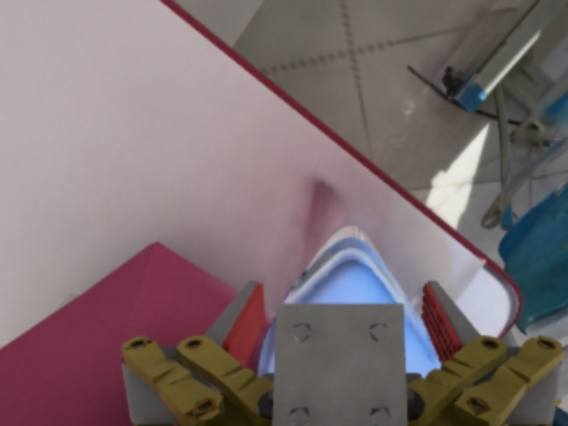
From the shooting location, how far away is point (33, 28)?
266mm

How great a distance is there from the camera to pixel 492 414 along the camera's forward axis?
0.275 feet

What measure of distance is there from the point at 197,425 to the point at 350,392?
0.048 metres

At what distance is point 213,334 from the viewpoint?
0.145m

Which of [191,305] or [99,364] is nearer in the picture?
[99,364]

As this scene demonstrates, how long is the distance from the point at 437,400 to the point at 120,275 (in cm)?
20.7

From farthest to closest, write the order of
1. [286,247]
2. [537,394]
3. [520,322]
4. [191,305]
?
[520,322] > [286,247] > [191,305] > [537,394]

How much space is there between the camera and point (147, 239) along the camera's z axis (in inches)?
11.39

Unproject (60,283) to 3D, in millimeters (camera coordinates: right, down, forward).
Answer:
(-167, 55, 312)

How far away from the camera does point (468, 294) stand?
25.2 cm

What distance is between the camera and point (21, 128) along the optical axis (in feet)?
0.936

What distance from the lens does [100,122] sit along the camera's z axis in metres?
0.273

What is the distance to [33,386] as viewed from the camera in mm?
171

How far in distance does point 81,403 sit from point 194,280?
0.105 metres

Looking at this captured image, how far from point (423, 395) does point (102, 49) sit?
280 millimetres

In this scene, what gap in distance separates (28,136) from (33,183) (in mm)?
34

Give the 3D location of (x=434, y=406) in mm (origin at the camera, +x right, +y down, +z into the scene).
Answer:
(42, 53, 90)

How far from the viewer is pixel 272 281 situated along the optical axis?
0.917ft

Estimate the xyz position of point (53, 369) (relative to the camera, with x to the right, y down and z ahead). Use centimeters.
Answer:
(-9.9, 7.0, 18.0)

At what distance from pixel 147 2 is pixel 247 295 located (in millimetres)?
203

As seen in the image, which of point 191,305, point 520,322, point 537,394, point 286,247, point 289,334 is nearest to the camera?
point 289,334

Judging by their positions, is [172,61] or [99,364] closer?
[99,364]

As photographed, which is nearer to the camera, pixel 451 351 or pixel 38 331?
pixel 451 351
